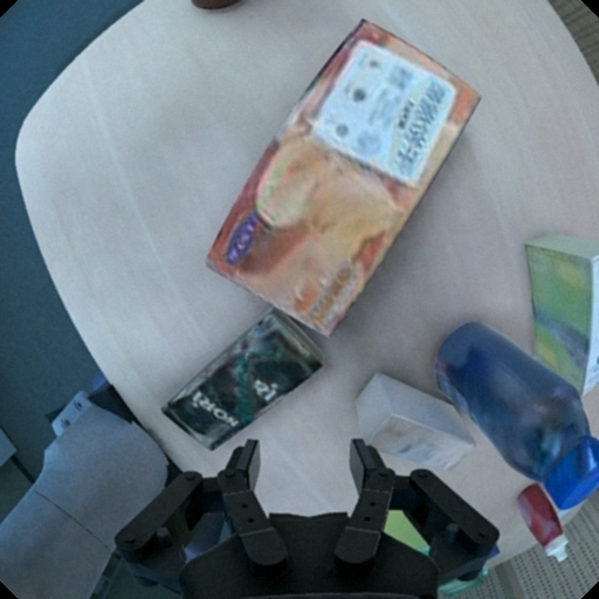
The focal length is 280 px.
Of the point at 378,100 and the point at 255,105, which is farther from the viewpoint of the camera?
the point at 255,105

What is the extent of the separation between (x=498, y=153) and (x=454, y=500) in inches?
9.93

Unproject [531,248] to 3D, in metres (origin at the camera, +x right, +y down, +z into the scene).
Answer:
(0.205, -0.045, 0.188)

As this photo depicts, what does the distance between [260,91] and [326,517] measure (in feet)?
0.876

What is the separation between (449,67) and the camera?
159 millimetres

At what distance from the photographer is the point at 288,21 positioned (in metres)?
0.157

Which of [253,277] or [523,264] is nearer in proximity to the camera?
[253,277]

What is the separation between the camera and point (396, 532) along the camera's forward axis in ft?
0.829

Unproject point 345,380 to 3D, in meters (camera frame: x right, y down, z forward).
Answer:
(0.041, 0.073, 0.244)

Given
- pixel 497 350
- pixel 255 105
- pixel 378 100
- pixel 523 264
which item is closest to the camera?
pixel 378 100

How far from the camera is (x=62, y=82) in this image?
169mm

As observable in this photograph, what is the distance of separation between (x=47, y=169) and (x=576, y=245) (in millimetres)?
510

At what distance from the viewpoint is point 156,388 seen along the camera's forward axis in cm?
26.1

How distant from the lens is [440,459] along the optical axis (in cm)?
19.3

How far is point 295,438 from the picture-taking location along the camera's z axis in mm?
267

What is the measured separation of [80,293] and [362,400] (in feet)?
0.990

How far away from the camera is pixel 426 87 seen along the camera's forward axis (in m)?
0.129

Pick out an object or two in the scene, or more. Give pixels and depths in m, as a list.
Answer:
- small white box [410,428]: 0.183 m
- orange biscuit box [310,187]: 0.154 m
- black snack packet [275,341]: 0.209 m
- red ketchup bottle [534,497]: 0.267 m
- dark blue bottle [511,383]: 0.131 m
